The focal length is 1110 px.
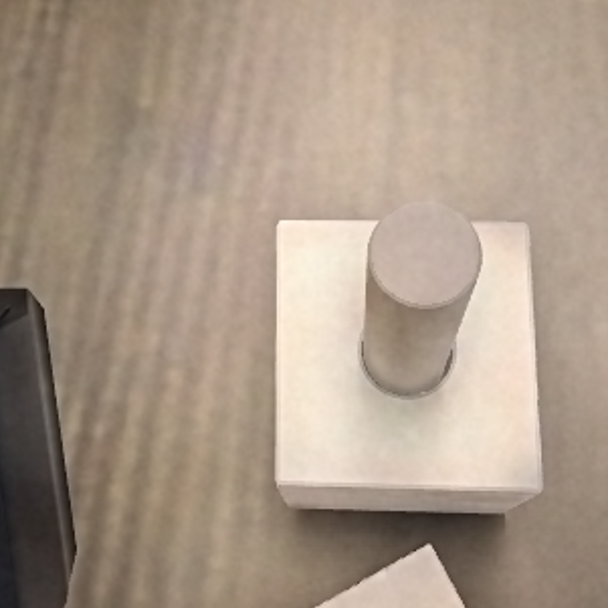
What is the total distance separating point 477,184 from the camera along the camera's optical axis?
0.156m

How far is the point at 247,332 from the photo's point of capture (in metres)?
0.151

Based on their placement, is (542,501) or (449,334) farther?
(542,501)

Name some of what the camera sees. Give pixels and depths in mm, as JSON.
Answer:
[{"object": "wooden stick", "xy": [425, 241], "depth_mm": 88}]

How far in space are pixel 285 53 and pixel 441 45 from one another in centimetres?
2.3

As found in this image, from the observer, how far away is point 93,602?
0.468ft

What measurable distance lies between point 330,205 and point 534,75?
0.036 m

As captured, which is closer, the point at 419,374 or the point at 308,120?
the point at 419,374

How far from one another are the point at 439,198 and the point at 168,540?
59 mm

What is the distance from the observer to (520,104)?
15.9cm

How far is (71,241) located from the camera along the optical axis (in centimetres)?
15.5

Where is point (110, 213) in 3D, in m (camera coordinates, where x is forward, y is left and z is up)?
(0.156, 0.027, 0.013)

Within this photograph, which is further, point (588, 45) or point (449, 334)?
point (588, 45)

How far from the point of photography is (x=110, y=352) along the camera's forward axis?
0.496ft

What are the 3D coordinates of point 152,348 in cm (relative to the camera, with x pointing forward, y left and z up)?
(15.1, 2.0, -0.6)

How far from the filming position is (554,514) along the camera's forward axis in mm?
144

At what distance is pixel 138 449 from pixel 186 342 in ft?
0.051

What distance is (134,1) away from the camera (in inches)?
6.49
